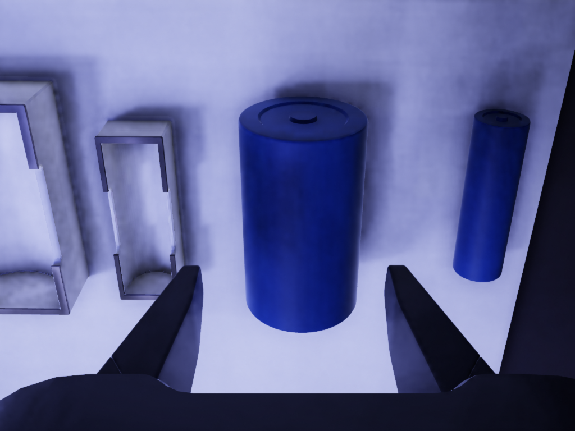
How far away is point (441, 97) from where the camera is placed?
0.169 meters

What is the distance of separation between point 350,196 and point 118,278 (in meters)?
0.078

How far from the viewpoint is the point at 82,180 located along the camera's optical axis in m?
0.182

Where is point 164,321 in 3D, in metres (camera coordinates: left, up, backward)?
(0.026, -0.022, -0.126)

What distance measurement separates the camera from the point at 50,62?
6.49 inches

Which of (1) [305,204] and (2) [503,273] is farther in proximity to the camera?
(2) [503,273]

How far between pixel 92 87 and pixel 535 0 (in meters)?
0.120

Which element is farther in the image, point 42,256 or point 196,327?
point 42,256

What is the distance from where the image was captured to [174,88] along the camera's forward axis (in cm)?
16.8

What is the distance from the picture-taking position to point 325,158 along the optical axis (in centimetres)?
14.3

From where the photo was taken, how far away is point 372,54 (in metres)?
0.163

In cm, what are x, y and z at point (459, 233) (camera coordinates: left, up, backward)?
(-5.1, -0.5, -18.1)

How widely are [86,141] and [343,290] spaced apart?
0.280 ft

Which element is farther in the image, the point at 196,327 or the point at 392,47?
the point at 392,47

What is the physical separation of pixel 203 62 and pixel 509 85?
0.084 metres

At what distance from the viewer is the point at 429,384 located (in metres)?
0.116

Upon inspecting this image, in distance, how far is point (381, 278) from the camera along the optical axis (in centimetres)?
19.9
